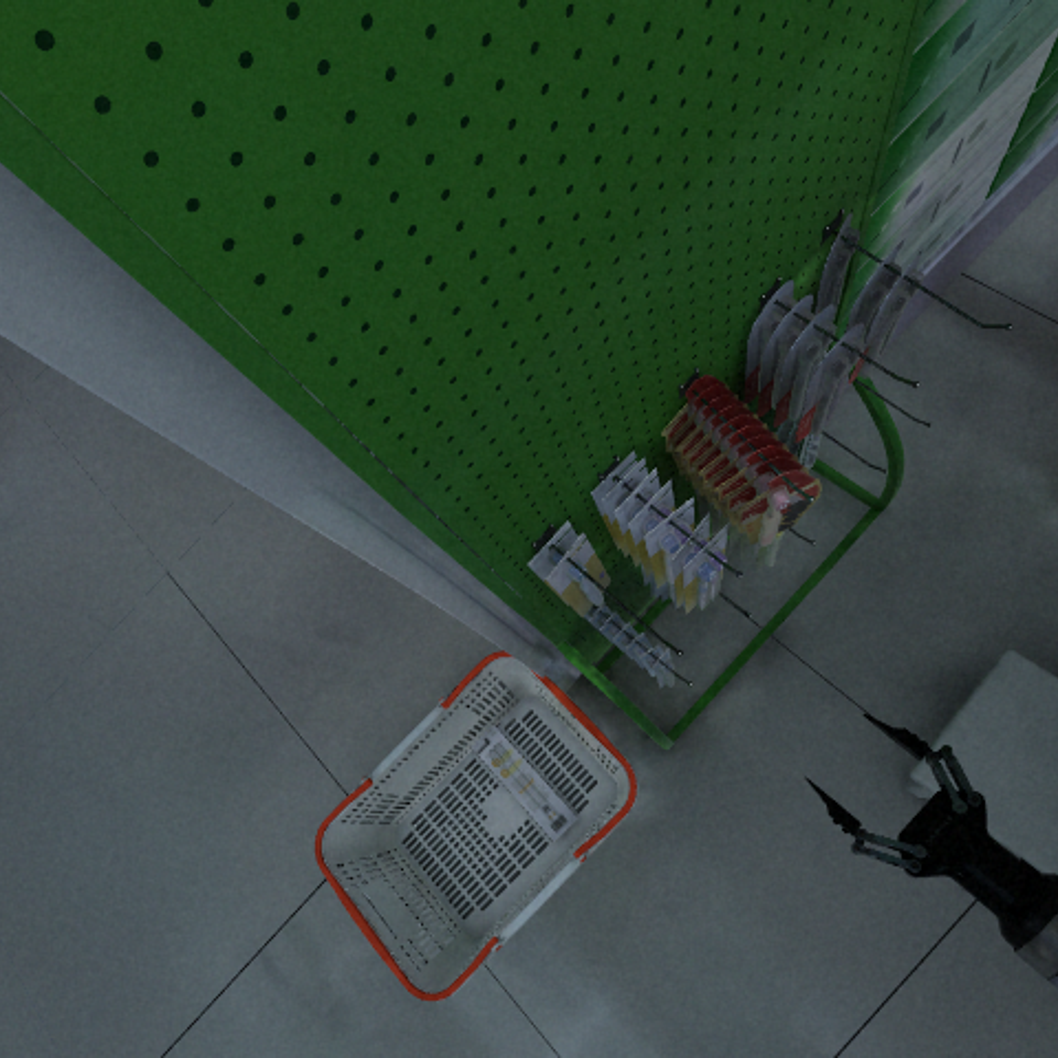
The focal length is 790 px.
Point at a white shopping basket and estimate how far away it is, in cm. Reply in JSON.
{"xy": [466, 825], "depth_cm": 152.8}
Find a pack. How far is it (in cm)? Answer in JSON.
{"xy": [794, 400], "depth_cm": 94.1}
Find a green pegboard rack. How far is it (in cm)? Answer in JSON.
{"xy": [100, 42], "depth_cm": 25.3}
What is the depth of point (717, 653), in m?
1.49
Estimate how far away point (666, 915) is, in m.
1.38
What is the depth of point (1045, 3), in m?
0.94
